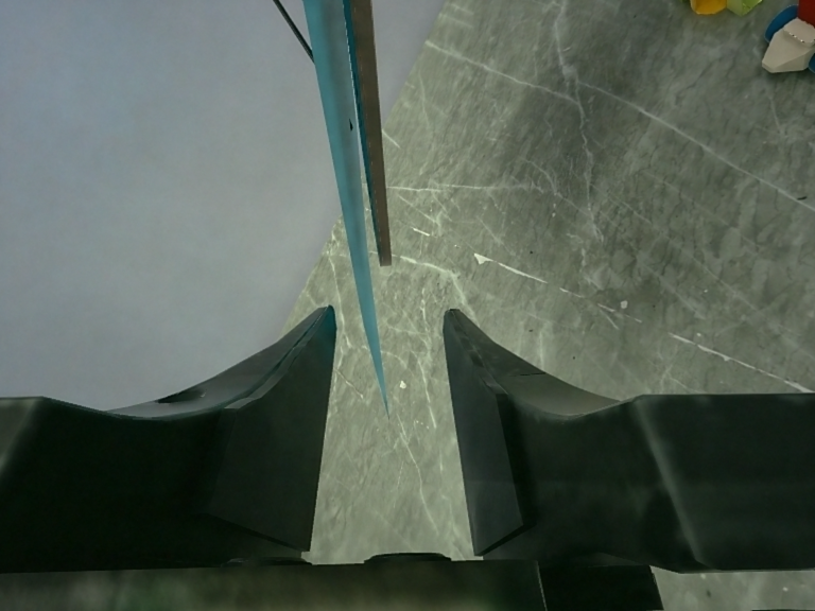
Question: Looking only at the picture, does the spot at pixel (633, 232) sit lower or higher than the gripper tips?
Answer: higher

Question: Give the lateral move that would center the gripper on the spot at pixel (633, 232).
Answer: right 22.1 centimetres

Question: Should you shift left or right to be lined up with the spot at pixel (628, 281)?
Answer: right

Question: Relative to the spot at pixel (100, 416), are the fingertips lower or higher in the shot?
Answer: higher

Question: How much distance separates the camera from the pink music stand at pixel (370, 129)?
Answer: around 11.5 centimetres

